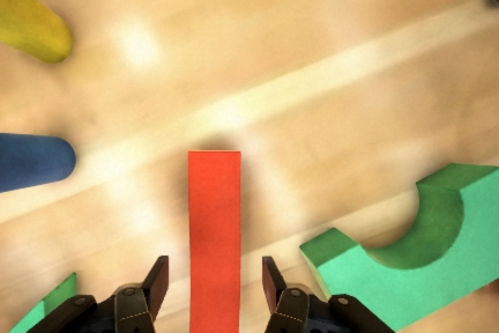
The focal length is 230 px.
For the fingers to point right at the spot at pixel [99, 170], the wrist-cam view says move up.
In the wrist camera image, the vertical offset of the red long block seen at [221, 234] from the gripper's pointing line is 2.0 centimeters up.
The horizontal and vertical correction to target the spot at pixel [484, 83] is 22.5 centimeters right and 13.5 centimeters up.
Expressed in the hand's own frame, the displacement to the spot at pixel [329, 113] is 9.5 centimeters right, 11.0 centimeters up and 4.5 centimeters forward.
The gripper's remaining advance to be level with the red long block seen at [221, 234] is 0.8 centimeters.
